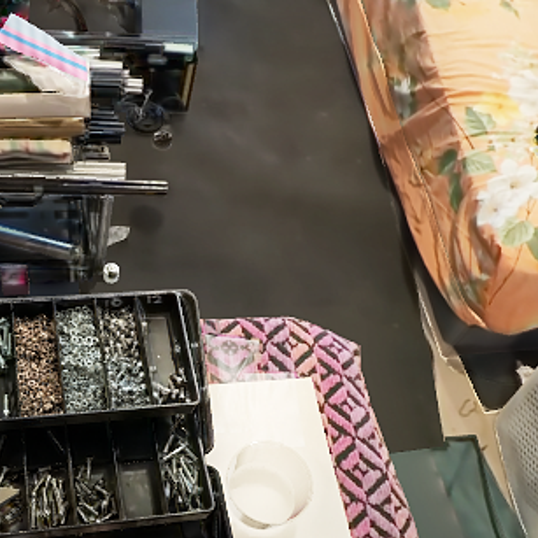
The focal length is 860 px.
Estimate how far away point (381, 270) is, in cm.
210.0
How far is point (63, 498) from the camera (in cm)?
84.3
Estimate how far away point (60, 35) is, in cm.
199.3
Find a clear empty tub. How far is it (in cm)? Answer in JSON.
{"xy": [267, 493], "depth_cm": 95.0}
